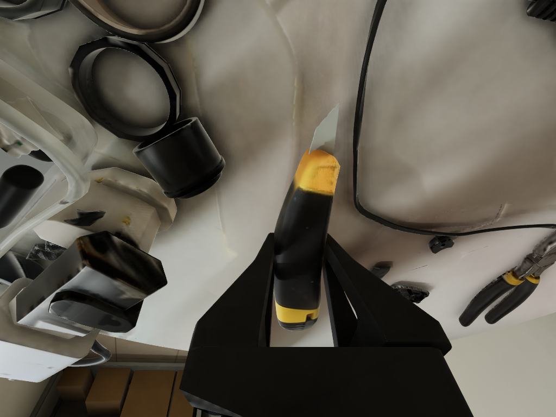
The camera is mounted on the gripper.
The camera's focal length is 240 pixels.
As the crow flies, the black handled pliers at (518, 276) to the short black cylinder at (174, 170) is 0.322 m.
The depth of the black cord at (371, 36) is 0.092 m.
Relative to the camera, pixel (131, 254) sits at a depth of 0.089 m.
